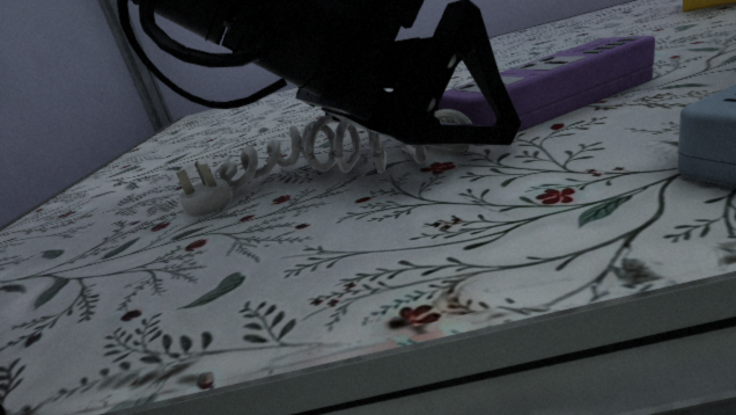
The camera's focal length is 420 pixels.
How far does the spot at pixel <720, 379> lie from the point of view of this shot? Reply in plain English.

It's about 113 millimeters away.

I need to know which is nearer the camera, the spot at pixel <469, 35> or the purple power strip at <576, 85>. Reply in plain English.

The spot at pixel <469, 35>, I think.

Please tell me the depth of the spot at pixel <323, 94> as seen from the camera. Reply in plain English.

Estimated at 221 millimeters.

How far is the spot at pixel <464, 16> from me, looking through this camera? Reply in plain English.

Its depth is about 180 millimeters.

